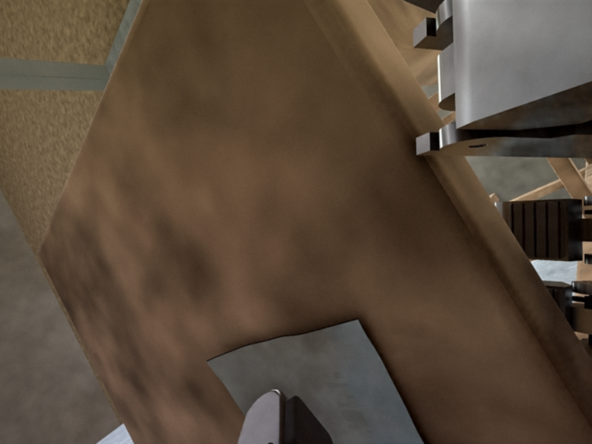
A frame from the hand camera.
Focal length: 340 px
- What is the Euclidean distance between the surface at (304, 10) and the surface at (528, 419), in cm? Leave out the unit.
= 10.5
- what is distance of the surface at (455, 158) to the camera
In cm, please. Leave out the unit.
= 8.5
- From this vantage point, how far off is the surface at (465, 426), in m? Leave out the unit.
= 0.084
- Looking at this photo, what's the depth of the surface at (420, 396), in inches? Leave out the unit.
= 3.5
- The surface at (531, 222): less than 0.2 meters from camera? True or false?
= True
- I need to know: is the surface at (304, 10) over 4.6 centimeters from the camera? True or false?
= True
